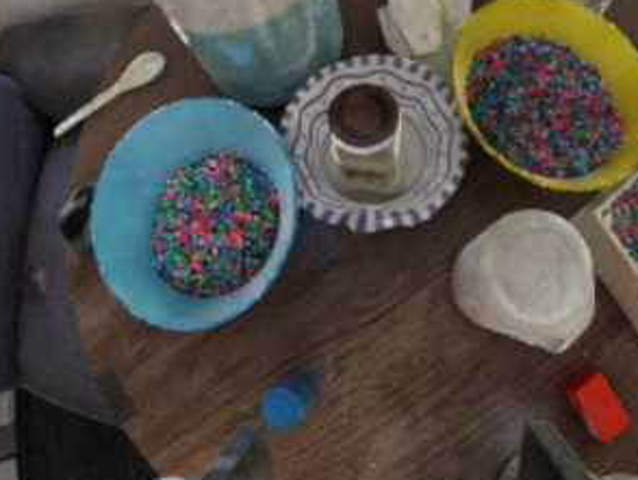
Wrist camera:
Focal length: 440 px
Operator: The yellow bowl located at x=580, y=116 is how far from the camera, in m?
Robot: 0.308 meters
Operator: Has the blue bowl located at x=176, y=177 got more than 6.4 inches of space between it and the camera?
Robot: yes
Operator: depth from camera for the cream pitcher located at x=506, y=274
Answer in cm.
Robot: 23.5 centimeters
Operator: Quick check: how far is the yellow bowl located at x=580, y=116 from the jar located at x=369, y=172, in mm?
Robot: 190 millimeters
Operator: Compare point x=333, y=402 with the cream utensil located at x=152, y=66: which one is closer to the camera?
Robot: point x=333, y=402
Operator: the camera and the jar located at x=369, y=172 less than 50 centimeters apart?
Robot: yes
